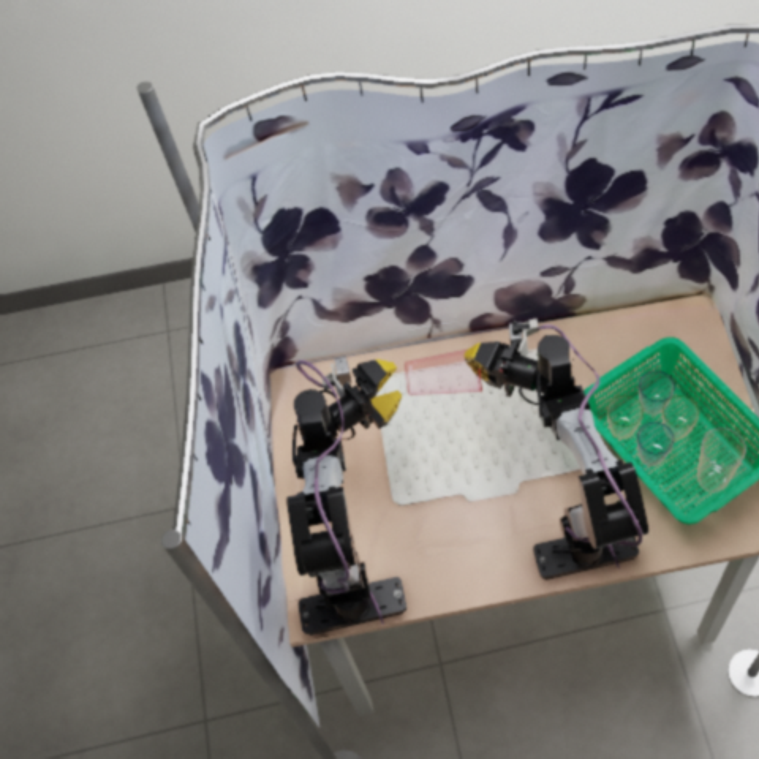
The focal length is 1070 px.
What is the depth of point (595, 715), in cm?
267.7
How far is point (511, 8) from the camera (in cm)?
279.8
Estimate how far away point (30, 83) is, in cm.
263.7
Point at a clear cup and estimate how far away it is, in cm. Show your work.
Location: (726, 460)
Edge pixels: (699, 457), (739, 463)
Apparent size = √((739 - 699)² + (463 - 457)²) = 40 px
True size ≈ 7.8 cm
Distance from the camera = focal length · true size / apparent size = 1070 · 7.8 / 40 = 208.7 cm
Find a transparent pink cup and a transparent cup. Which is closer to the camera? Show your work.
Transparent pink cup: at (448, 375), depth ≈ 199.0 cm
Transparent cup: at (652, 446), depth ≈ 221.8 cm
Compare the depths: 199.0 < 221.8
Closer to the camera: transparent pink cup
